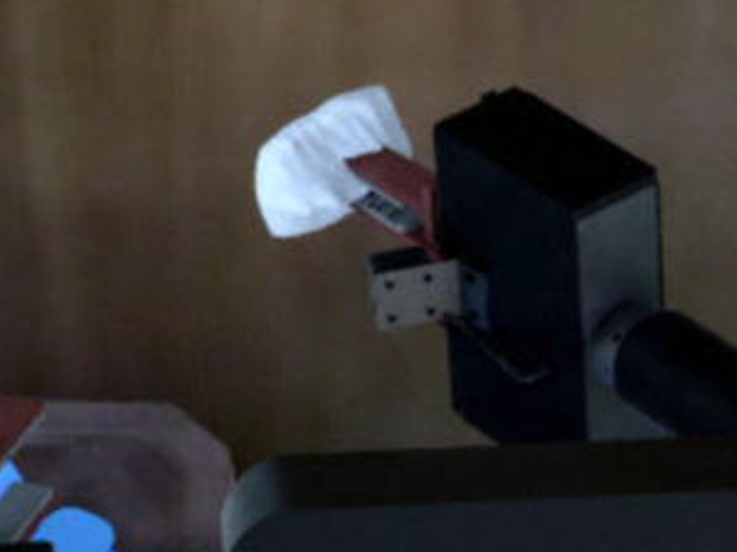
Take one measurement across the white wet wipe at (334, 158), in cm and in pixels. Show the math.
True size ≈ 7.0 cm
Edges: (259, 202), (399, 122)
Size in pixels = √((399 − 259)² + (202 − 122)²) = 161 px
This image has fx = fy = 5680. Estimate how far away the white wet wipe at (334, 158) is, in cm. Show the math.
Distance = focal length × true size / size in pixels = 5680 × 7.0 / 161 = 247.0 cm
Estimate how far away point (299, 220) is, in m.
2.334
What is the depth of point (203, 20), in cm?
262.5
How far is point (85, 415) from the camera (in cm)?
250.6
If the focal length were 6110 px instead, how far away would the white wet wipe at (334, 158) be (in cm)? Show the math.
Distance = focal length × true size / size in pixels = 6110 × 7.0 / 161 = 265.7 cm
